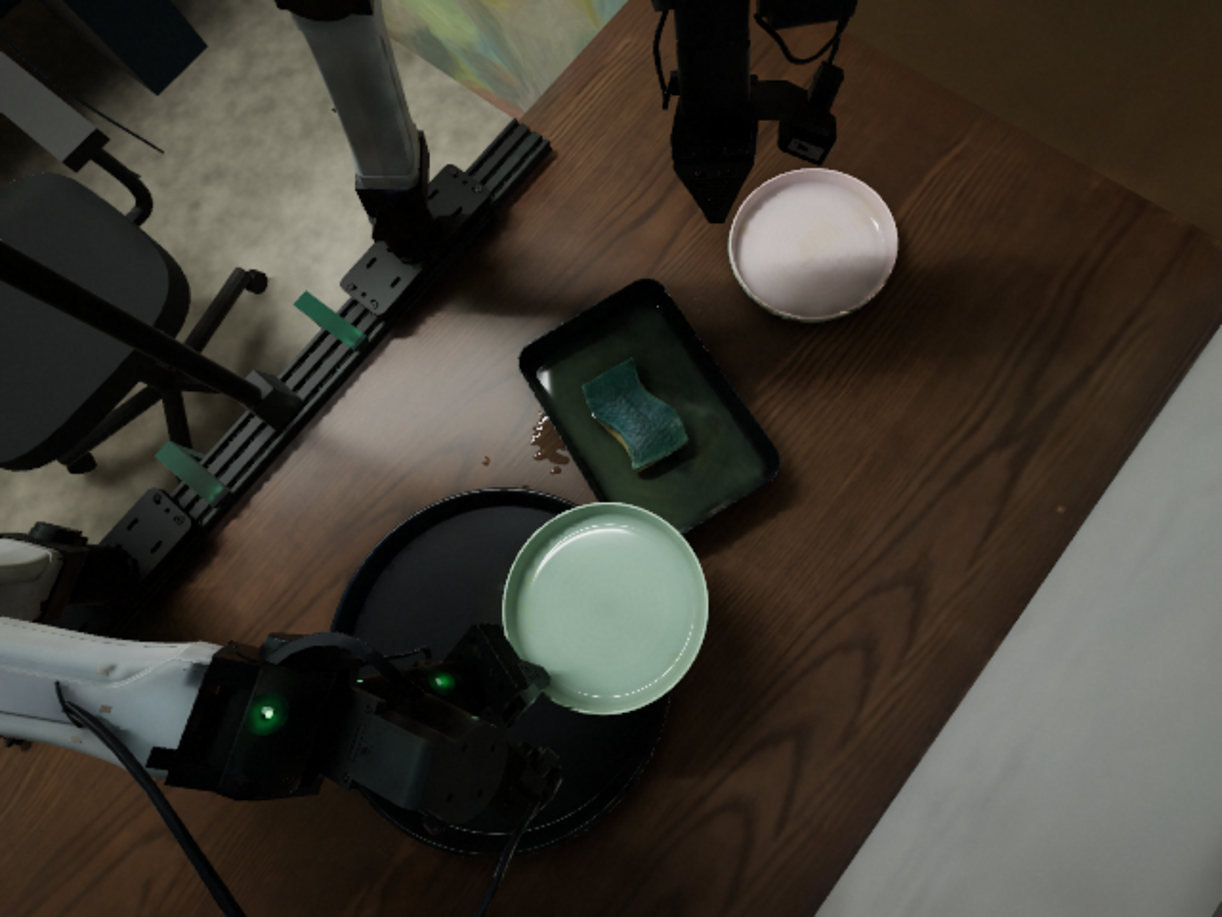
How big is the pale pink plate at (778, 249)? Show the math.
Physical size ~ 18.5 cm
Edge pixels: (729, 243), (896, 243)
Size in the image = 896 - 729 = 167 px
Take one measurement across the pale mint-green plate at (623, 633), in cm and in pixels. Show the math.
Physical size ~ 18.5 cm
Edge pixels: (552, 519), (663, 695)
Size in the image = sqrt((663 - 552)**2 + (695 - 519)**2) = 208 px
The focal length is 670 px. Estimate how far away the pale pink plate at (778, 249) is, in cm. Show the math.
Depth = focal length * physical size / size in the image = 670 * 18.5 / 167 = 74.2 cm
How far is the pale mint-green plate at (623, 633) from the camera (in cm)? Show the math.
Depth = focal length * physical size / size in the image = 670 * 18.5 / 208 = 59.6 cm
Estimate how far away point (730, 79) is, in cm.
51.0
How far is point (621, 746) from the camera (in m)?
0.675
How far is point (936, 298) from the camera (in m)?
0.759
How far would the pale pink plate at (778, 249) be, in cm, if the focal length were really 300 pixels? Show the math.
Depth = focal length * physical size / size in the image = 300 * 18.5 / 167 = 33.2 cm
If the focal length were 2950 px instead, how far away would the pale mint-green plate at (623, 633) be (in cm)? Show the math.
Depth = focal length * physical size / size in the image = 2950 * 18.5 / 208 = 262.4 cm
